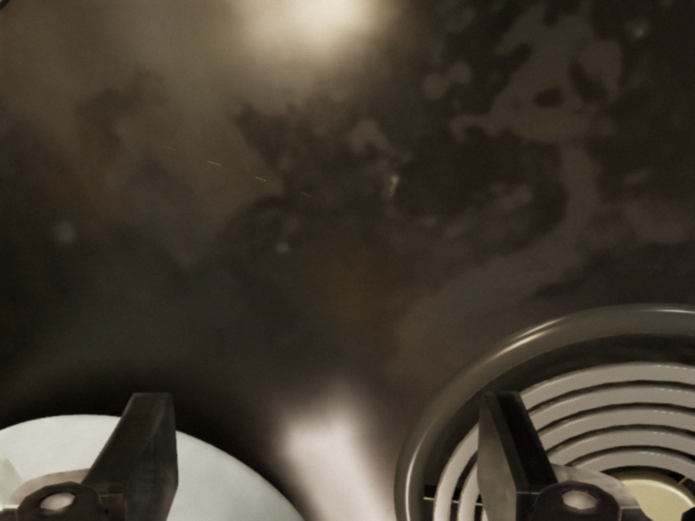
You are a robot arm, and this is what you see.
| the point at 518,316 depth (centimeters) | 34.6 |
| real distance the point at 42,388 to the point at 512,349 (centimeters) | 22.9 |
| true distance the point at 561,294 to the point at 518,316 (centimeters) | 2.1 |
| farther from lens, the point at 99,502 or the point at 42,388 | point at 42,388 |
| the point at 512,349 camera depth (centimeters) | 35.0 |
